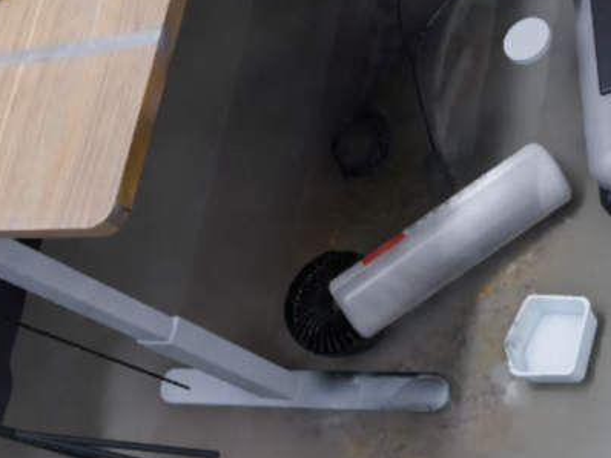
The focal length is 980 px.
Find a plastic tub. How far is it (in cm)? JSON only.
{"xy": [544, 346], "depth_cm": 166.1}
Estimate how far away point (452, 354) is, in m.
1.75
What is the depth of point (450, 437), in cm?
170.5
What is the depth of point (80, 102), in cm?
108.0
